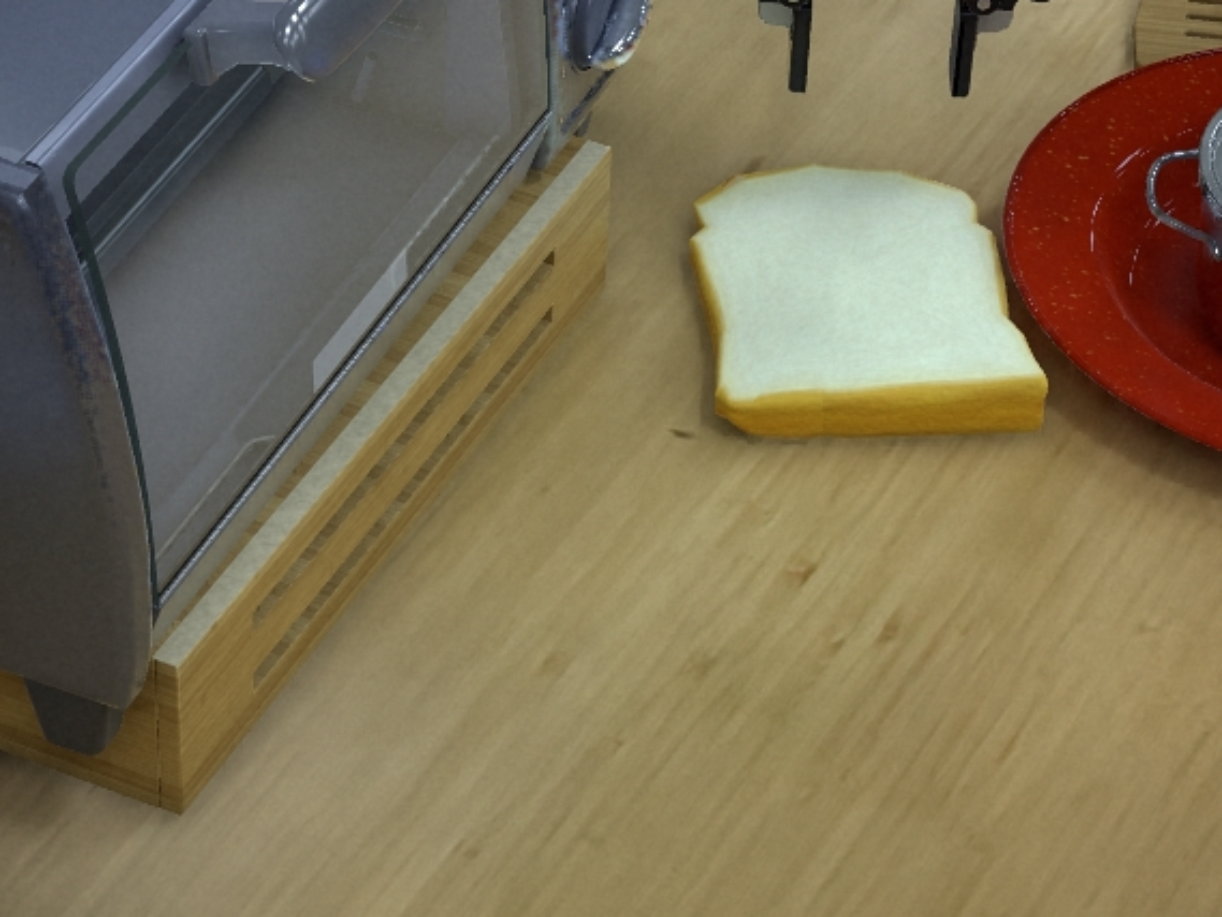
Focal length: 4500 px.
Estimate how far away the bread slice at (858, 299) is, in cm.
157.9
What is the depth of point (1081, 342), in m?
1.551
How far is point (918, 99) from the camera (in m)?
1.704
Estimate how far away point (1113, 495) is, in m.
1.529
